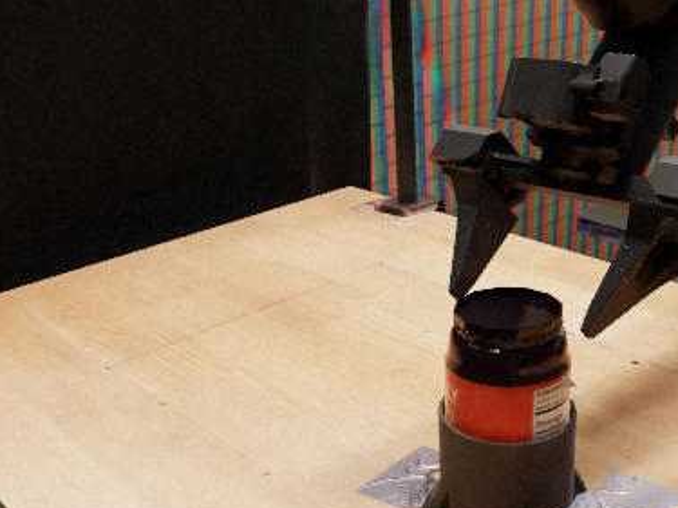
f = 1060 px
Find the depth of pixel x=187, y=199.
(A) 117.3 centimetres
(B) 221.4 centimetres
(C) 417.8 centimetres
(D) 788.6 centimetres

(A) 117.3 centimetres

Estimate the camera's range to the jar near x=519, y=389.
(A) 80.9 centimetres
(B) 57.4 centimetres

(B) 57.4 centimetres

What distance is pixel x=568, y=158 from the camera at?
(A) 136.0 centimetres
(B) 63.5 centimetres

(B) 63.5 centimetres

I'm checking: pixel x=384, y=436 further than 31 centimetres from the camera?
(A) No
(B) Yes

(B) Yes

